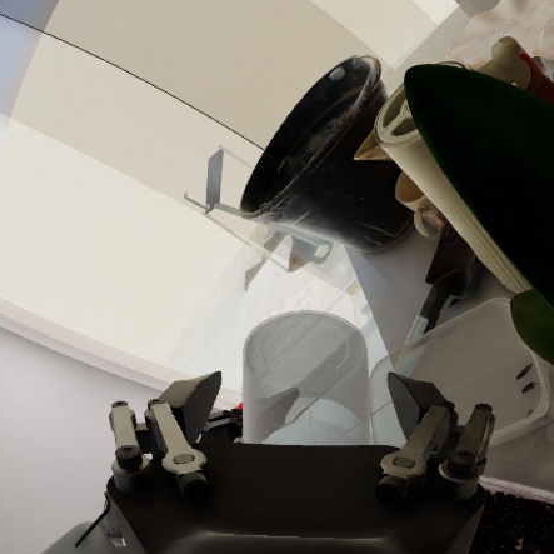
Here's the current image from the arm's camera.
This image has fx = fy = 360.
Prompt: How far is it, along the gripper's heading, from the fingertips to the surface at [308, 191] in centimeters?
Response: 31.1

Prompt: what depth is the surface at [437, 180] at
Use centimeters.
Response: 26.9

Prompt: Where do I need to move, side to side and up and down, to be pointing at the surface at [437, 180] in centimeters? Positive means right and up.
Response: (+10.4, +12.1)

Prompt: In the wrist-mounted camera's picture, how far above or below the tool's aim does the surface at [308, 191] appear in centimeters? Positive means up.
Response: +13.9

